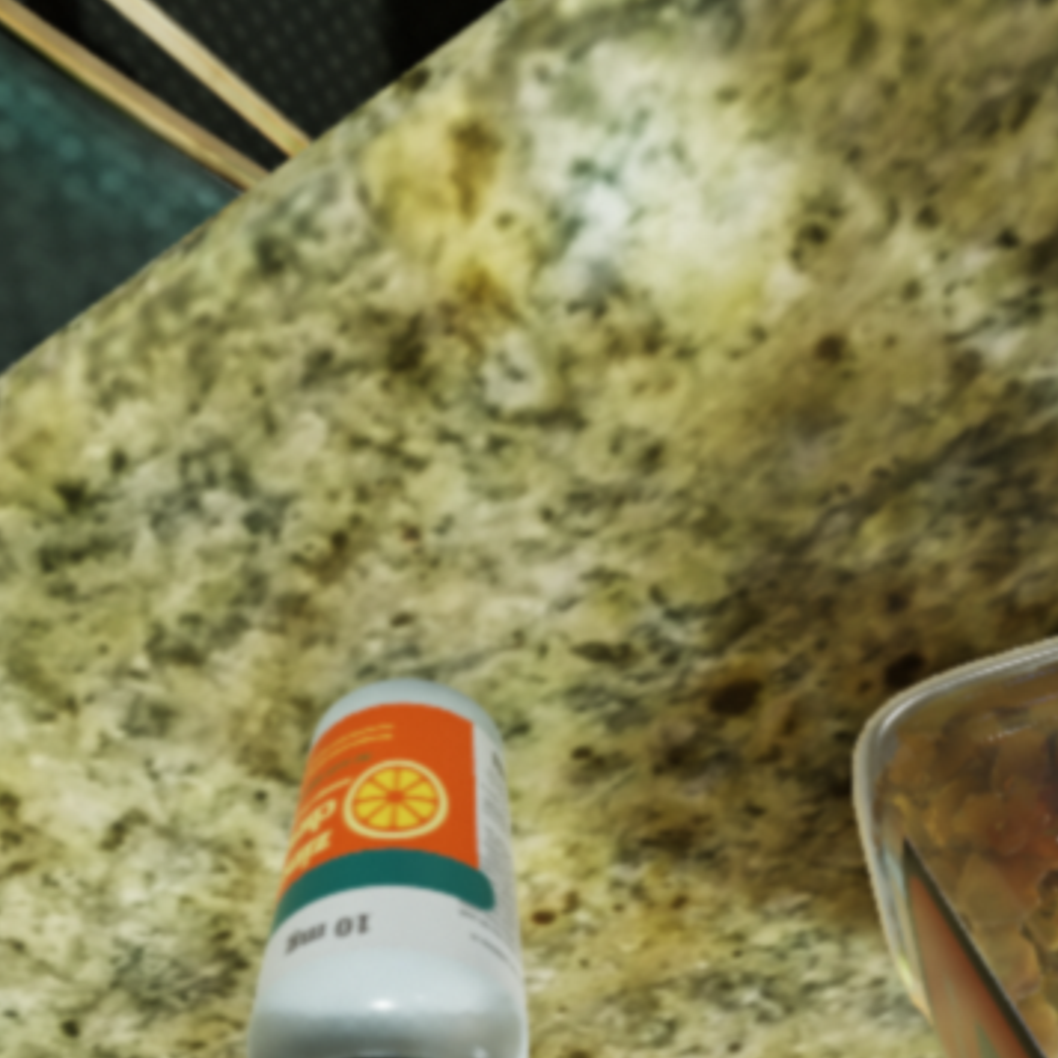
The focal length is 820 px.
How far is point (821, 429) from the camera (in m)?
0.17
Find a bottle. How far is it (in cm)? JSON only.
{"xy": [387, 964], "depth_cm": 13.3}
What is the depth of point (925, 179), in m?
0.15
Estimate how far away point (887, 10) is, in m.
0.14
